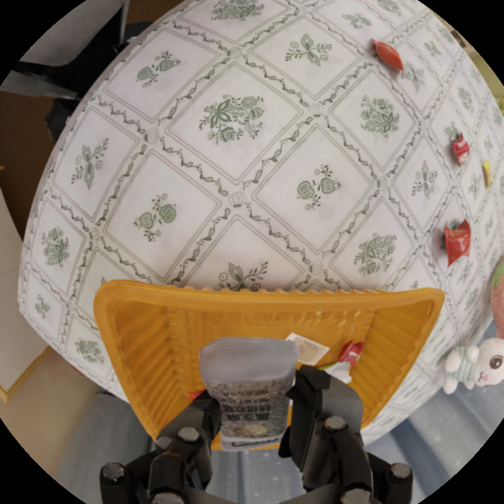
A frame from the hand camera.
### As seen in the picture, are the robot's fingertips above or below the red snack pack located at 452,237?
Below.

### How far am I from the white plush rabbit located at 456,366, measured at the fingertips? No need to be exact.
Around 41 cm.

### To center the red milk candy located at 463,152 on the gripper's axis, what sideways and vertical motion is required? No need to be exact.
25 cm right; 21 cm up.

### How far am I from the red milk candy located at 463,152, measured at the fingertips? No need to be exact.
Around 33 cm.

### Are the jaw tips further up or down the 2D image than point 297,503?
Up.

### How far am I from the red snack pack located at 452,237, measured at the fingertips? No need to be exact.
Around 25 cm.

